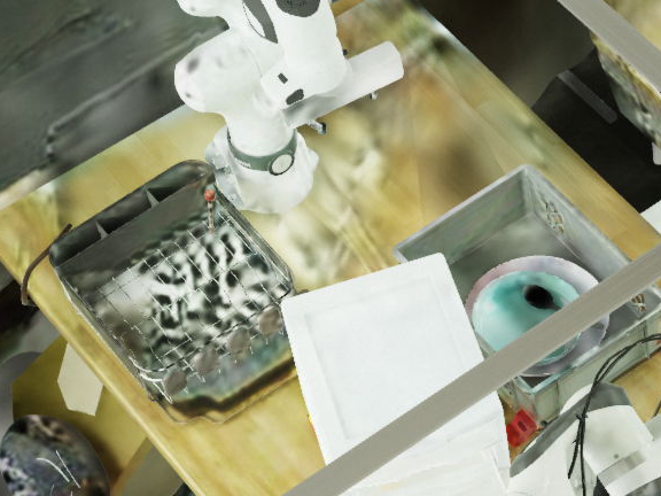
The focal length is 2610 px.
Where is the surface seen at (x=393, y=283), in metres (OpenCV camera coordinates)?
(0.099, 0.055, 4.128)

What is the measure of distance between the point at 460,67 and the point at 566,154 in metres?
0.29

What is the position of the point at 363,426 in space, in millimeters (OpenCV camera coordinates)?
(50, 272, 3974)

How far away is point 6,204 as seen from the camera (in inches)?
188.83

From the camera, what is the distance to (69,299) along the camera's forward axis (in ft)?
14.85

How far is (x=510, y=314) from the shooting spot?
14.511 feet

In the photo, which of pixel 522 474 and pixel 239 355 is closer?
pixel 522 474

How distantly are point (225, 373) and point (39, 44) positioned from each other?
679 mm

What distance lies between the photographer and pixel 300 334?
161.05 inches

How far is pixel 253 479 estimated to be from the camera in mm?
4304

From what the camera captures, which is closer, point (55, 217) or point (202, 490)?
point (202, 490)

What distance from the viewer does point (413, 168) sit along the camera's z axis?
4.66 meters

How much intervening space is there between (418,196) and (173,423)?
613 millimetres

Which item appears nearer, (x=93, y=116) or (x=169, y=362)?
(x=169, y=362)

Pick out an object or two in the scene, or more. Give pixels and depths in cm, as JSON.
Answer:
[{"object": "dish rack", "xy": [272, 316], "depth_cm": 434.2}]

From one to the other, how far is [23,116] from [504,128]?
863 mm

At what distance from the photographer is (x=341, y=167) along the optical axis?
468.8 centimetres

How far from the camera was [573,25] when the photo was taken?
5625 millimetres
